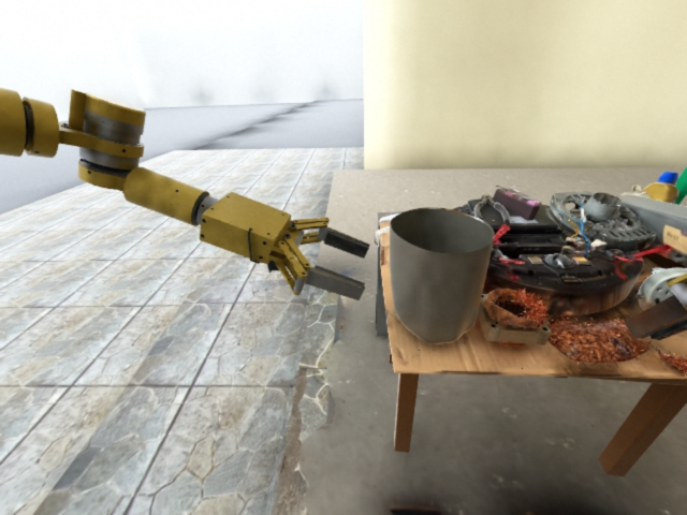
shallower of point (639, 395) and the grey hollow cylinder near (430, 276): The grey hollow cylinder near (430, 276)
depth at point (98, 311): 136 centimeters
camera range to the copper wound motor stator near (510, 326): 41 centimeters
